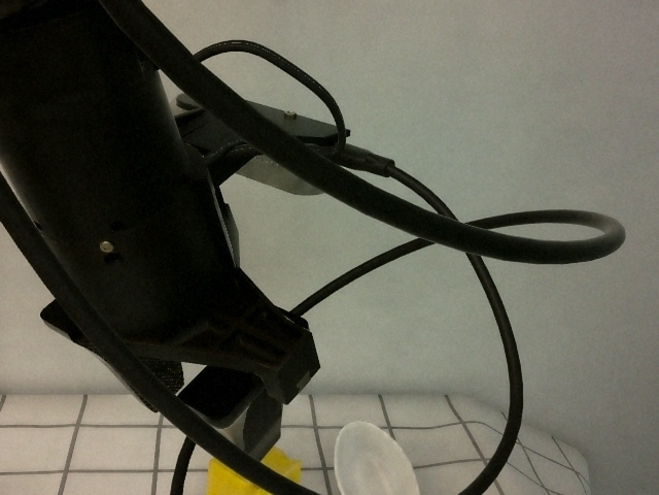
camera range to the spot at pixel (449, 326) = 19.9 inches
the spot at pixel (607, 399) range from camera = 21.8 inches
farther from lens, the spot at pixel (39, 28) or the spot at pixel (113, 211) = the spot at pixel (113, 211)
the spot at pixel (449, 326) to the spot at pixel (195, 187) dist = 11.1 inches
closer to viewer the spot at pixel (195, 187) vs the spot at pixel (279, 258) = the spot at pixel (195, 187)
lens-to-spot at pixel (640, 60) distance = 18.0 inches
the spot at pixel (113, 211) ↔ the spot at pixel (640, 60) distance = 13.8 inches
